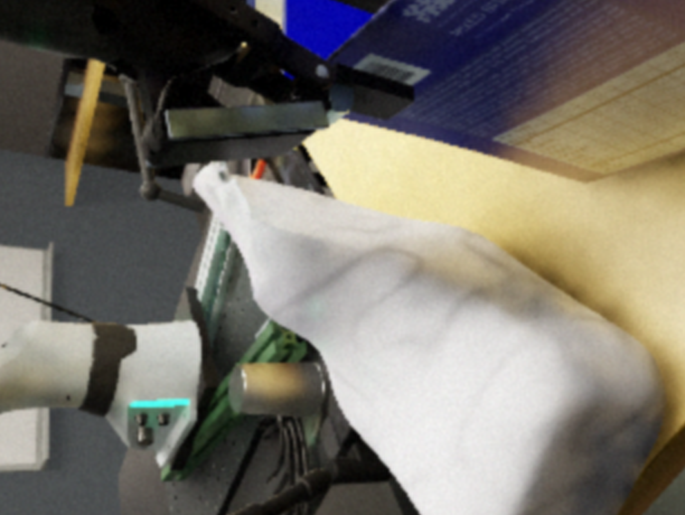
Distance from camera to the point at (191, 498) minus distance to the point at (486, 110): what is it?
695 millimeters
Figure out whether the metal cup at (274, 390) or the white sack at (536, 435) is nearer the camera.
the white sack
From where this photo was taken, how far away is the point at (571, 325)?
361 millimeters
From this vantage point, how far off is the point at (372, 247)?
383 millimeters
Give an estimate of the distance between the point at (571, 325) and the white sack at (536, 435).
71 millimeters
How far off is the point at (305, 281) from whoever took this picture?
372 millimeters
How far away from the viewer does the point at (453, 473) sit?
347 millimeters
